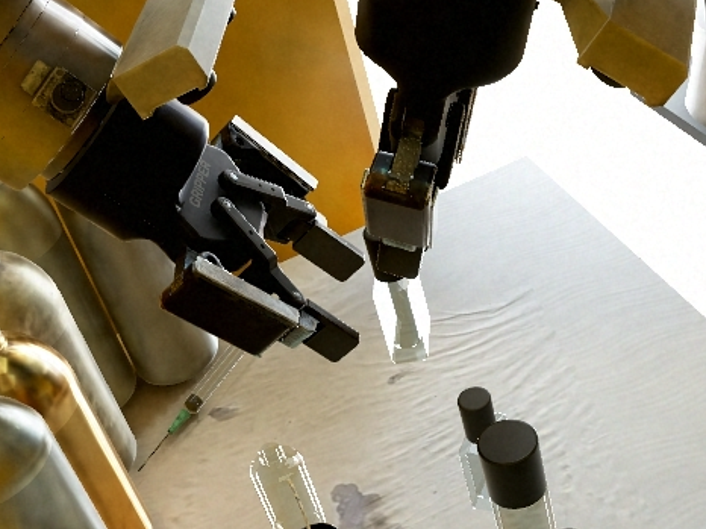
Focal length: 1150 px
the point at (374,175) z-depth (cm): 48.2
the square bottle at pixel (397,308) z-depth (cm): 58.9
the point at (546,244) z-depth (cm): 85.6
